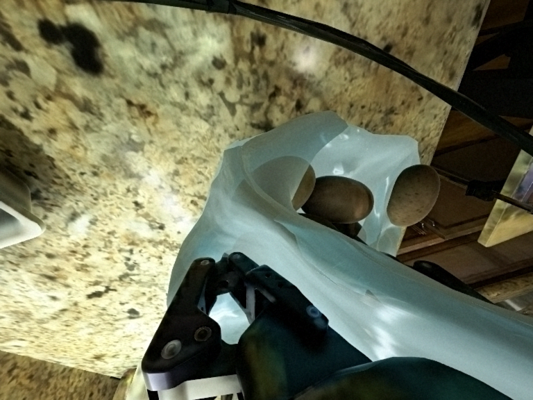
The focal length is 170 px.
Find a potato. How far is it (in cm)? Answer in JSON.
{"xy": [407, 206], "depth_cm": 16.8}
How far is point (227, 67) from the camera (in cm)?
11.2
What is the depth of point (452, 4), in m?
0.113
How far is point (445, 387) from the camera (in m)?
0.029
